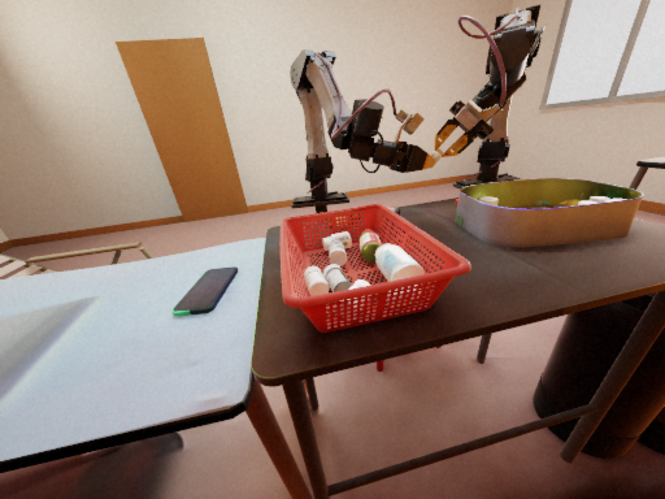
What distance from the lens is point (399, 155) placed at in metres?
0.557

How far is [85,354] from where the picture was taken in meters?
0.357

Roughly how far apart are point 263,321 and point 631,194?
738 millimetres

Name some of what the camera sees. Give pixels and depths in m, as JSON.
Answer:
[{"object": "white label bottle", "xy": [338, 254], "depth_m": 0.443}, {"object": "black phone", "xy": [209, 294], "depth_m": 0.449}, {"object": "green bottle", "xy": [369, 251], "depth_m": 0.442}, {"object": "red plastic basket", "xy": [453, 264], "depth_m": 0.306}, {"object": "metal tin", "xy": [542, 204], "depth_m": 0.637}]

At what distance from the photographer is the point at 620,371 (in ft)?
1.862

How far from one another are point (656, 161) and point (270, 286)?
67.17 inches

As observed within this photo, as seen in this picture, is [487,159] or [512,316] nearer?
[512,316]

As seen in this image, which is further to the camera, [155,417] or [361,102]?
[361,102]

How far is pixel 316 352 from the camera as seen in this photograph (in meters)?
0.288

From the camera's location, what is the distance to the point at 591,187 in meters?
0.553

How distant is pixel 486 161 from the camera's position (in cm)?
85.4

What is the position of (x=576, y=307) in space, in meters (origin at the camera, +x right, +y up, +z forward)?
(0.322, -0.077, 0.320)

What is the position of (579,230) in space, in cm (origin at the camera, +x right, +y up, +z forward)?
(45.9, 3.5, 44.8)

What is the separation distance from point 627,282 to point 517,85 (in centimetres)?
41.1

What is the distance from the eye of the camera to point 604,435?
69.6 cm

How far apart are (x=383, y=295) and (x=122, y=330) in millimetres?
427

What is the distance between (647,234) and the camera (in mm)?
463

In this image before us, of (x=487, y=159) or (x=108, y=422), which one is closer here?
(x=108, y=422)
